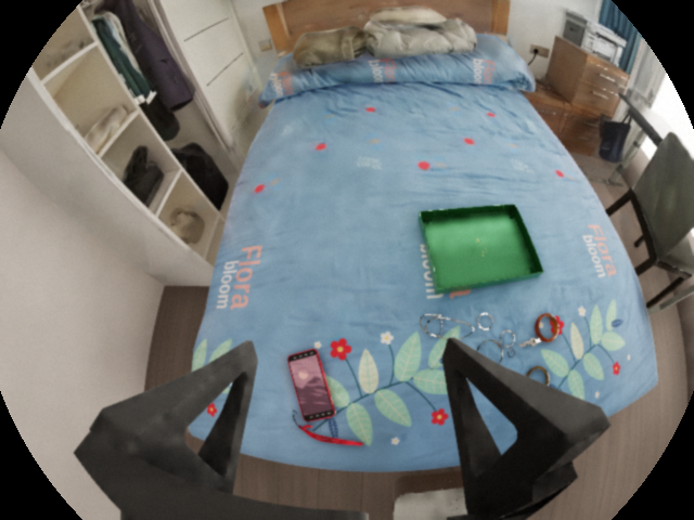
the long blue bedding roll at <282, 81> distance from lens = 1086 millimeters
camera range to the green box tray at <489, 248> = 604 millimeters
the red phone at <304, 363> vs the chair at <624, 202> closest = The red phone
